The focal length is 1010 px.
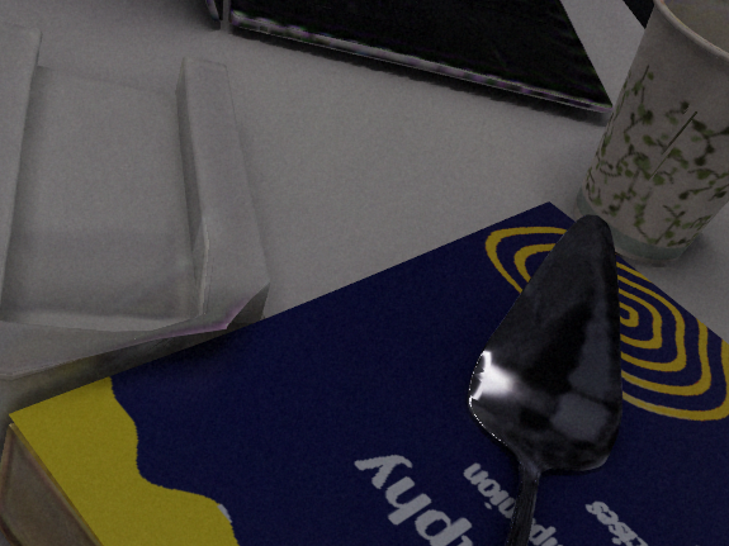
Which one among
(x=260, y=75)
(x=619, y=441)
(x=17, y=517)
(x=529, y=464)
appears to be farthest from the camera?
(x=260, y=75)

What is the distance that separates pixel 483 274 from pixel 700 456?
0.317ft

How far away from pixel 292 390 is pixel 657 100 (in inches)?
9.50

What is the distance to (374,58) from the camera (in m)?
0.56

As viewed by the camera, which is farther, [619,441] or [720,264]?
[720,264]

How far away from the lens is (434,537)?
0.27 metres

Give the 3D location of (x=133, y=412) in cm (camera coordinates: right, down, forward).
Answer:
(-6.1, 3.7, 26.6)

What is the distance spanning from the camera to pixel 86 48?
1.600ft

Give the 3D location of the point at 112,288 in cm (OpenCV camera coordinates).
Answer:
(-8.1, 0.5, 32.3)

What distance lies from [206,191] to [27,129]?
0.281 ft

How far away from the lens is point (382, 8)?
59.6 cm

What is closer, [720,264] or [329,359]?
[329,359]

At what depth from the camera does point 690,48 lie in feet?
1.39

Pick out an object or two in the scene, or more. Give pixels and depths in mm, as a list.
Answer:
- patterned paper cup (696, 80): 427 mm
- metal utensil (564, 387): 316 mm

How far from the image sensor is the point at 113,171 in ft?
1.25

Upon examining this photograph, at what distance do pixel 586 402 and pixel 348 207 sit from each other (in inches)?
6.80

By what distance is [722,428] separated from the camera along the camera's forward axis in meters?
0.34

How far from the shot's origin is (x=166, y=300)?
1.067 ft
